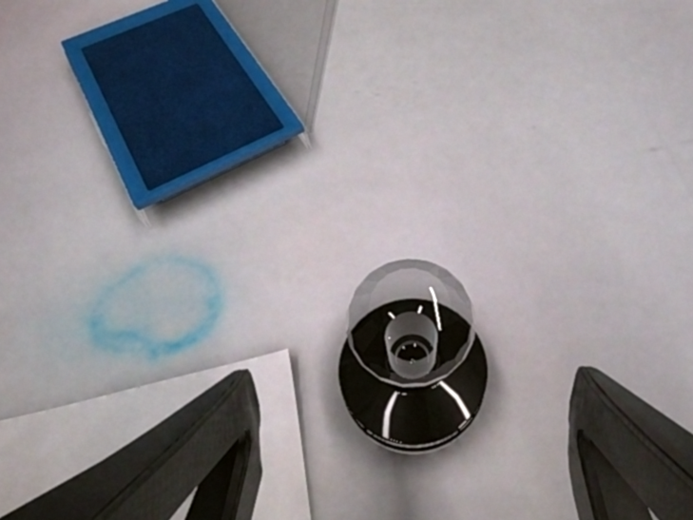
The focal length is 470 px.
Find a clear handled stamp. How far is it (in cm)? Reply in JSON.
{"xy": [431, 367], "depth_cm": 11.4}
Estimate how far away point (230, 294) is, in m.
0.204
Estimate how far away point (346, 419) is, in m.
0.179
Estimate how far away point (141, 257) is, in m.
0.214
